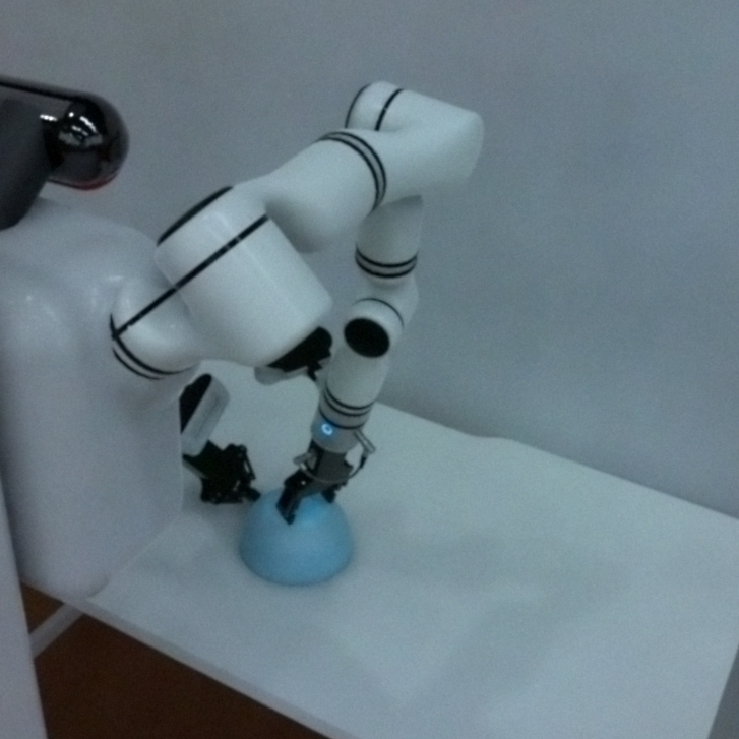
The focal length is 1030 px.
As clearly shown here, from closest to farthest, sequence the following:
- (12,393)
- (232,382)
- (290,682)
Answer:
(12,393) < (290,682) < (232,382)

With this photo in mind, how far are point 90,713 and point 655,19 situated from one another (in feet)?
5.198

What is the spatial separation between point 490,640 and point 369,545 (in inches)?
8.41

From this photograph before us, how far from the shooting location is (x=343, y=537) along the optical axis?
129.7 cm

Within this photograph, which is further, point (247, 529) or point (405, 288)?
point (247, 529)

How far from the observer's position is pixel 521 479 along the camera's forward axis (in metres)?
1.490

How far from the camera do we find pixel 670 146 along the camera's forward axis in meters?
1.264

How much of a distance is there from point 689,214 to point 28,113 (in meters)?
0.822

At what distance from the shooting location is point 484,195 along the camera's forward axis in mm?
1412

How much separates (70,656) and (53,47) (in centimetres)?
120.0

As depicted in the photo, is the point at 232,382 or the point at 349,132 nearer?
the point at 349,132

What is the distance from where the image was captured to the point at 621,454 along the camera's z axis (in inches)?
58.68

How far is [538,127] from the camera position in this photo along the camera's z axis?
1.333 m

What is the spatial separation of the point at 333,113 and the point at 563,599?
28.96 inches

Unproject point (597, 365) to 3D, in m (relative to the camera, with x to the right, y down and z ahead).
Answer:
(0.317, -0.005, 1.445)

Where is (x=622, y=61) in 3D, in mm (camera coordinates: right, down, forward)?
(300, -366, 1246)

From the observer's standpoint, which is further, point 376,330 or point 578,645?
point 578,645

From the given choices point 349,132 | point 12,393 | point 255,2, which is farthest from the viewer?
point 255,2

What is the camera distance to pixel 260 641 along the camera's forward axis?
1.196m

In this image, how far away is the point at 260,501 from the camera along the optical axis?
1313mm

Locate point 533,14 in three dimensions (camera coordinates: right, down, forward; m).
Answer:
(0.198, -0.431, 1.273)

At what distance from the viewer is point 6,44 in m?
1.710

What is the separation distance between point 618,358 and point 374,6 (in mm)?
572
